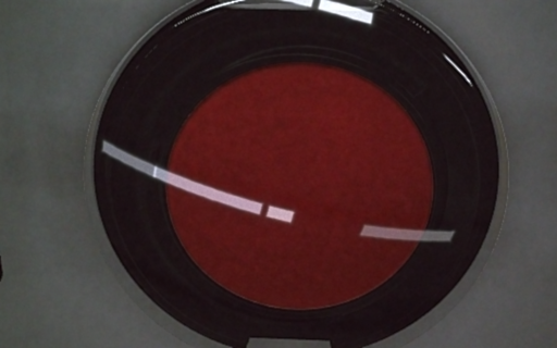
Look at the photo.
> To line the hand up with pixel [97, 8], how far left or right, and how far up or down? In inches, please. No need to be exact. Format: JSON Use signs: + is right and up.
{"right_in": -1, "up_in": 1}
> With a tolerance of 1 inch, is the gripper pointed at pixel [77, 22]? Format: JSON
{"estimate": false}
